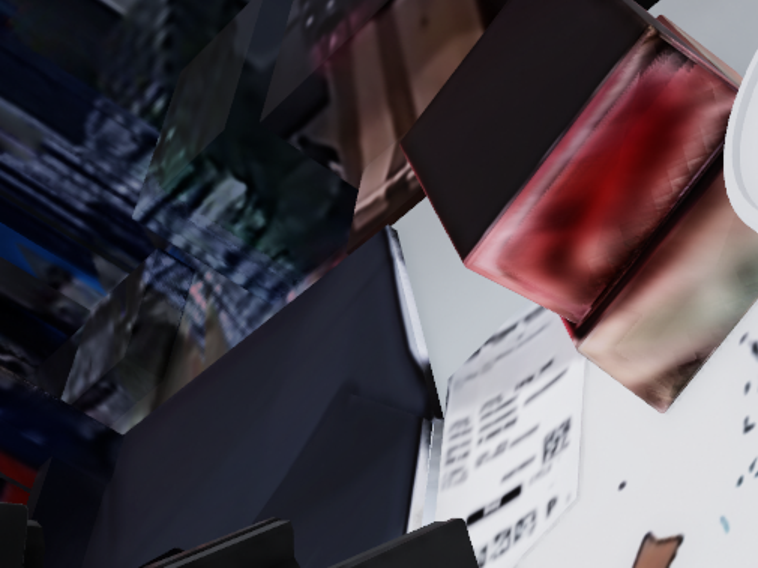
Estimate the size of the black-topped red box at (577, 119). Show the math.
Real size ≈ 15.5 cm
Edge pixels: (464, 265), (656, 19)
Size in the image = √((656 - 464)² + (265 - 19)²) = 312 px
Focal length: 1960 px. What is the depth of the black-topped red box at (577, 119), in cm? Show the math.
Distance from the camera = focal length · real size / size in the image = 1960 · 15.5 / 312 = 97.4 cm
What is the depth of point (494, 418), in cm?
116.5
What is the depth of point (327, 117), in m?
2.87
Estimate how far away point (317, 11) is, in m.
2.96
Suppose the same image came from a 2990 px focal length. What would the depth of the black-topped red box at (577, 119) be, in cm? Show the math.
Distance from the camera = focal length · real size / size in the image = 2990 · 15.5 / 312 = 148.5 cm
